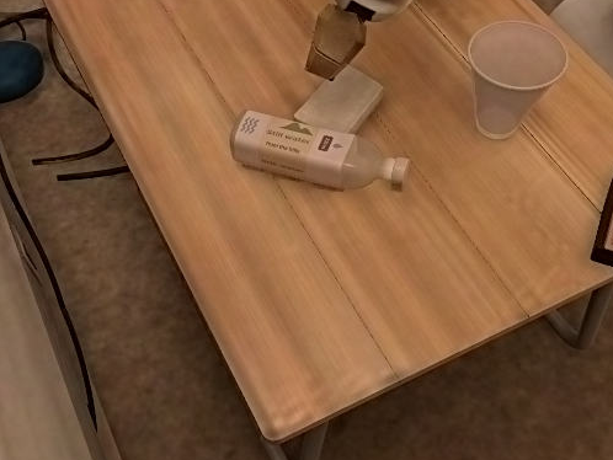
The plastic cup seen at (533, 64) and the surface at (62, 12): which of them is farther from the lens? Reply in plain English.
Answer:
For the plastic cup seen at (533, 64) versus the surface at (62, 12), the deeper object is the surface at (62, 12).
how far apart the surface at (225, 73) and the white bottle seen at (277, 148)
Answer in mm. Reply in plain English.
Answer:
Straight-line distance, the surface at (225, 73) to the white bottle seen at (277, 148): 200 mm.
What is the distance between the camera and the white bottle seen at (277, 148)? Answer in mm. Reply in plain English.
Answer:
Along the camera's viewing axis, the white bottle seen at (277, 148) is 878 mm out.
